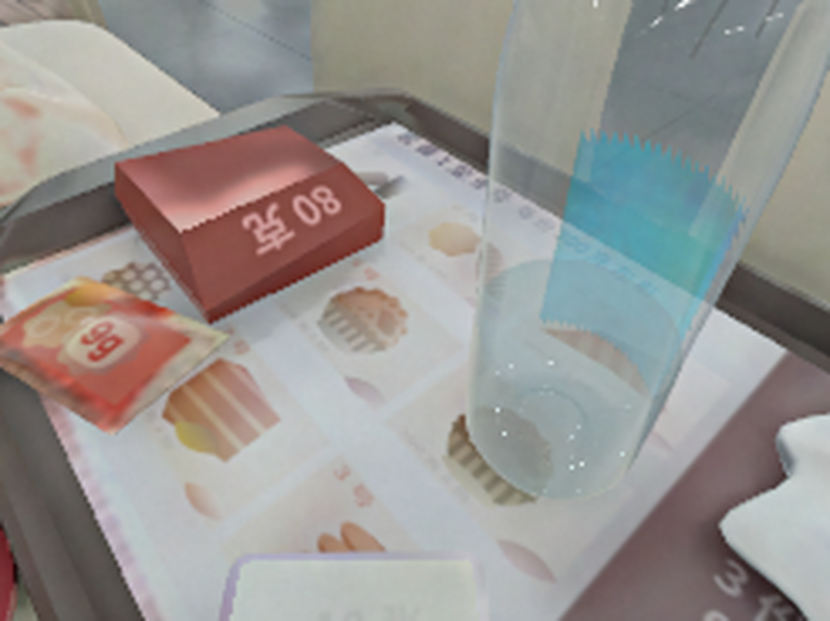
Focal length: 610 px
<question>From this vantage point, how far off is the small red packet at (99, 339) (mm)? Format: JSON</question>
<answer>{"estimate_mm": 258}</answer>
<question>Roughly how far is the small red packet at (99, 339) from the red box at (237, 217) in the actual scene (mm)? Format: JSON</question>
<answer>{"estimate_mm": 78}</answer>
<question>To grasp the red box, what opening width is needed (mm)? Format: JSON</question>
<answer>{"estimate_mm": 101}</answer>
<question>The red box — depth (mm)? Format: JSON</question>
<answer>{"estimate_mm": 282}</answer>
